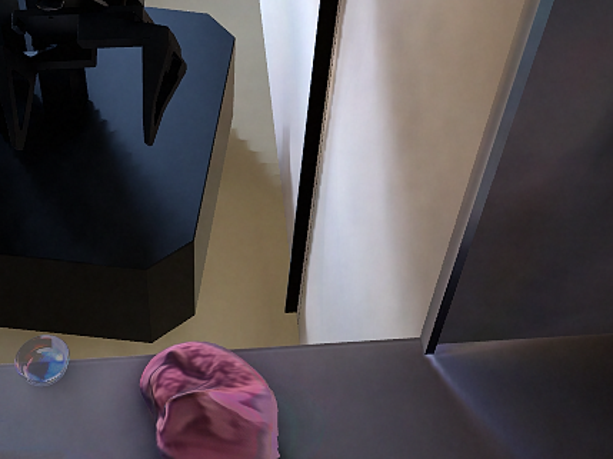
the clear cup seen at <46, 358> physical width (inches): 1.6
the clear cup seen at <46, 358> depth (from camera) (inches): 28.2
